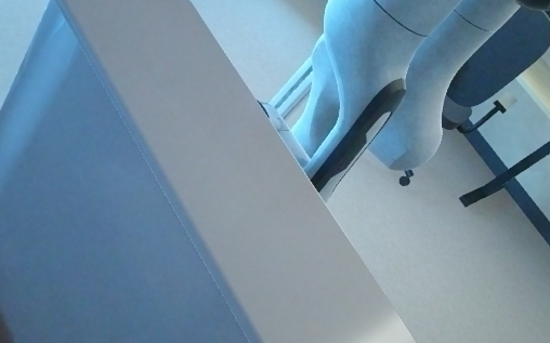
Looking through the camera, the spot at column 68, row 170 is about 444 millimeters away.
The scene depth at the spot at column 41, row 269 is 495 millimeters.
In the comparison between the spot at column 236, row 293 and the spot at column 350, row 263, the closer to the camera is the spot at column 236, row 293.
Between the spot at column 212, row 182 and the spot at column 34, row 275, the one lying at greater depth is the spot at column 34, row 275.
The spot at column 427, row 68 sits 754 millimeters from the camera.
The real-world distance between the spot at column 427, row 68 and the spot at column 350, row 263 is approximately 408 millimeters.
